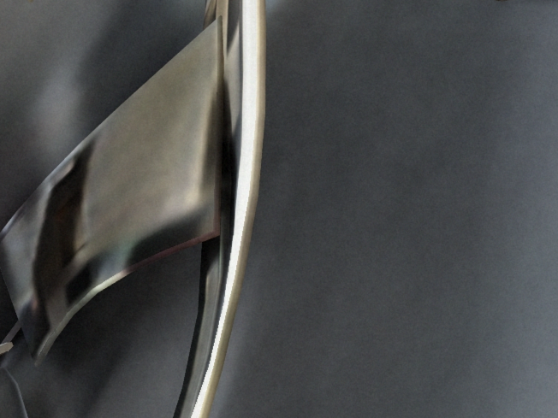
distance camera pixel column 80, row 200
0.684 metres.
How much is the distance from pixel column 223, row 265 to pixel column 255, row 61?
0.097 metres.
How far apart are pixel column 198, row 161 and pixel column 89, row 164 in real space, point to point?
0.071 metres.
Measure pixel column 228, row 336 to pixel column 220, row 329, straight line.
0.030 metres.
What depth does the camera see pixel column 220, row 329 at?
0.558 metres.
